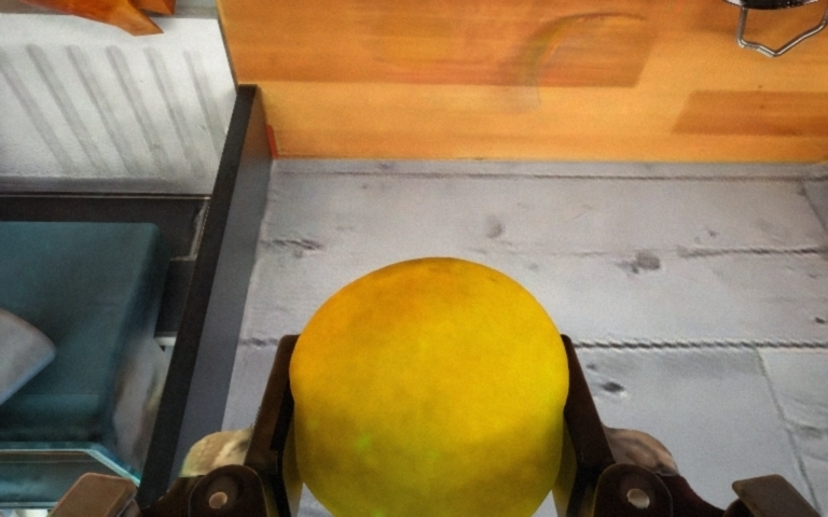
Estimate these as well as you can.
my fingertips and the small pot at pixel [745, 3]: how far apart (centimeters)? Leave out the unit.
19.3

